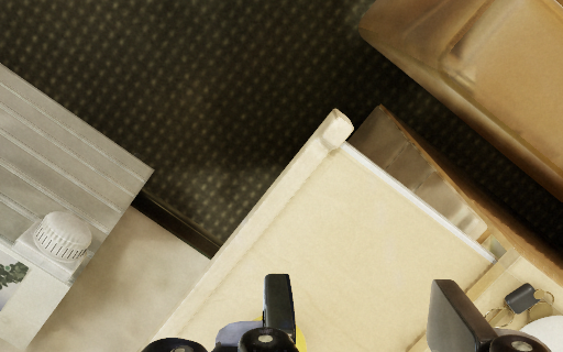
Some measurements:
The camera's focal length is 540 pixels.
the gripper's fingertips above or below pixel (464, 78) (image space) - below
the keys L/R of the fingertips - right
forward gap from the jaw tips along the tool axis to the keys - 11.8 inches
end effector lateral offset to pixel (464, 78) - right 5.7 inches
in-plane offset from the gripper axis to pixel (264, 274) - left 1.4 inches / down 5.7 inches
